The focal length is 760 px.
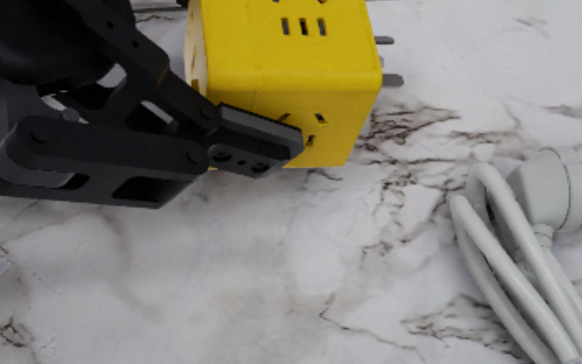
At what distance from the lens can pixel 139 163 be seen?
21.4 centimetres

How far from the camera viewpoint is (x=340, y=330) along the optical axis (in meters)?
0.29

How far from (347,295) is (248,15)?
4.53 inches

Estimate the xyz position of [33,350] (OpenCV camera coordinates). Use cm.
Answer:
(-9.6, 6.3, 28.7)

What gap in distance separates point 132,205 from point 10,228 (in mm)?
100

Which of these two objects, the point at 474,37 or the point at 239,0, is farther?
the point at 474,37

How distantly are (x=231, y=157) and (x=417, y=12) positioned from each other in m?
0.15

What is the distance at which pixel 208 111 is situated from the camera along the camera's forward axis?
24.0 centimetres

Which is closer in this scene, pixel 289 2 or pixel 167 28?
pixel 289 2

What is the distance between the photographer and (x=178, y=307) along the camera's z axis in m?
0.29

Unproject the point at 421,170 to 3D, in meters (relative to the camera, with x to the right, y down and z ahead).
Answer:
(0.056, -0.005, 0.325)

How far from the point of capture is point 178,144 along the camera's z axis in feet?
0.75

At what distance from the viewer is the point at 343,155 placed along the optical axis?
29.2 cm

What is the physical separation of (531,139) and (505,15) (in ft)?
0.23

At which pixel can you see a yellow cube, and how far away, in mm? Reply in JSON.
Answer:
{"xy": [332, 78], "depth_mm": 250}

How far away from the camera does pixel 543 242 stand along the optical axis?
0.28 metres

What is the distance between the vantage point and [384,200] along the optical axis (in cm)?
31.8

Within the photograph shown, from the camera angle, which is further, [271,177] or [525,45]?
[525,45]
